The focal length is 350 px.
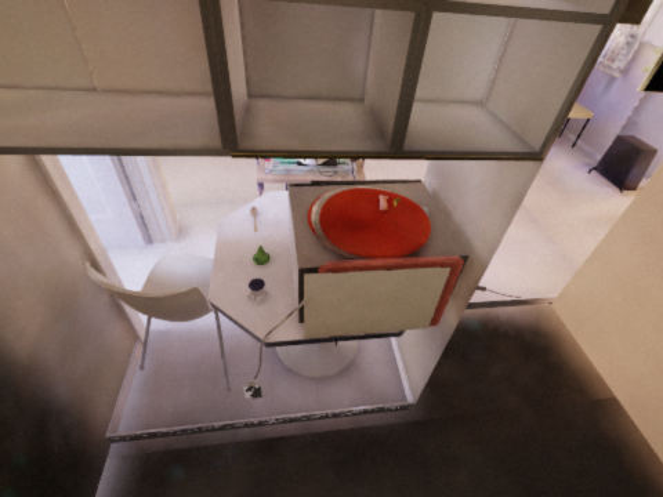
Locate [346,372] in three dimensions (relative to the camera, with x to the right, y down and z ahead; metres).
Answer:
(0.081, 0.670, 1.890)

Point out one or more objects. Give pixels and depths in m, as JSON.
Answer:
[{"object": "red round disc", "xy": [369, 236], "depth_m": 1.126}, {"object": "beige rectangular panel", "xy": [416, 289], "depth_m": 1.107}, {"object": "long red bar", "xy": [362, 265], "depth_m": 1.019}]

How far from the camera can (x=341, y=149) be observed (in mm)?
741

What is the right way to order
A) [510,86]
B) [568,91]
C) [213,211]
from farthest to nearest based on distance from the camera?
1. [213,211]
2. [510,86]
3. [568,91]

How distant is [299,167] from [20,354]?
137.0 cm

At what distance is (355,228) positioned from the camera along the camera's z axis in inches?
45.37

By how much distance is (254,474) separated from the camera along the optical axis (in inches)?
60.02

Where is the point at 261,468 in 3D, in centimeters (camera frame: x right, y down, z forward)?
(-30.3, 96.5, 154.1)

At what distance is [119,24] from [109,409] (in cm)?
153.1

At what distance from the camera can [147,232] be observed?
2.460 m

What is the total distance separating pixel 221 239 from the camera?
154.2 cm

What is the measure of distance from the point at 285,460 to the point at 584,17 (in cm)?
179.0

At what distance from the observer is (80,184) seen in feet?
6.924

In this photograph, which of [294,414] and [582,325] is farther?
[582,325]

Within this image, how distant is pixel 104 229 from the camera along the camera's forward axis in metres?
2.336

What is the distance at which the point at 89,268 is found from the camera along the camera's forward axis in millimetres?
1307

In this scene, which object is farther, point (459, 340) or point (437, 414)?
point (459, 340)

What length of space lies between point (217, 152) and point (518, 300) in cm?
218.8
